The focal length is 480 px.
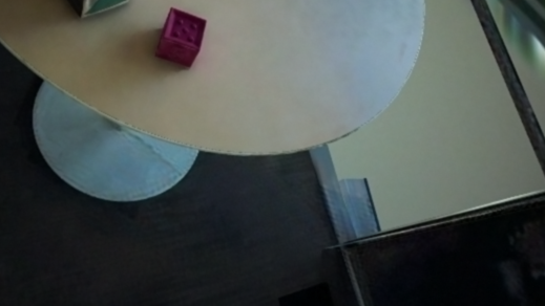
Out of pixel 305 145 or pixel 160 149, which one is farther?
pixel 160 149

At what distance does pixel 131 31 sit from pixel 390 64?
1.575 feet

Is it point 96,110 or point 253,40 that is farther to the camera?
point 253,40

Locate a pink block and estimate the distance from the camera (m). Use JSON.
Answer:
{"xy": [174, 37], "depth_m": 0.650}

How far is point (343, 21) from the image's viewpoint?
881 mm

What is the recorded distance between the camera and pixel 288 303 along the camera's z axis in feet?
5.920

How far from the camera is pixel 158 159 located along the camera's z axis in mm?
1743

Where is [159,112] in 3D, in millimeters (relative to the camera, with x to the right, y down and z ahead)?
(-159, -57, 660)

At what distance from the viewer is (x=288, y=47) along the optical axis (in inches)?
31.54

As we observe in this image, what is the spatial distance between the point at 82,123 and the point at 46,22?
3.603ft

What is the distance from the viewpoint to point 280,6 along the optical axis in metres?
0.822

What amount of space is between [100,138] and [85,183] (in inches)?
6.76

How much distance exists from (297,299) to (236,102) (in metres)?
1.282

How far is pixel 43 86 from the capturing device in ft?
5.368

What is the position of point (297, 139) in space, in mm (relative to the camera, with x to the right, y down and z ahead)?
(40, -21, 751)

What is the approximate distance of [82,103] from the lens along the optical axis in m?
0.616

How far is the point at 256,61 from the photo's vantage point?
2.503 feet

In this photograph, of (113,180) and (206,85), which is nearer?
(206,85)
